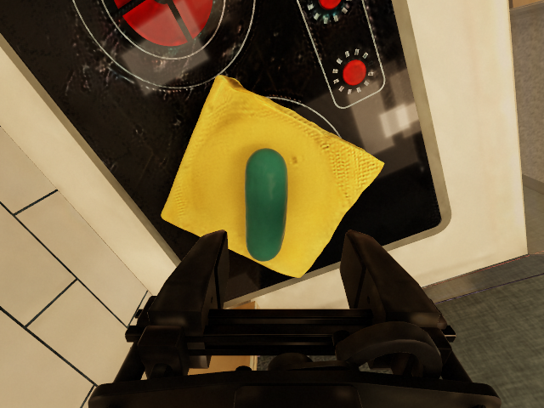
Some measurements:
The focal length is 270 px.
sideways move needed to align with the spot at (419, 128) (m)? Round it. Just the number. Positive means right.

0.08

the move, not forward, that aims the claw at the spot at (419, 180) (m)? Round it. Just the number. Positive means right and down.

(0.09, -0.01)

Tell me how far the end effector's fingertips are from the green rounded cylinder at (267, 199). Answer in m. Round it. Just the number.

0.03

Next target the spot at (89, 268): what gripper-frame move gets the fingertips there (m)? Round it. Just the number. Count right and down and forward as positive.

(-0.13, 0.04, 0.04)

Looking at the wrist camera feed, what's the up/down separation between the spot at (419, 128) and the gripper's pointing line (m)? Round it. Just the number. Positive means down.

-0.05

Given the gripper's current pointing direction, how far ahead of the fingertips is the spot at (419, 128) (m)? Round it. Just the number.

0.05

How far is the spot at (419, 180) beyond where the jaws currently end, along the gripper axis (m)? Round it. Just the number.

0.05

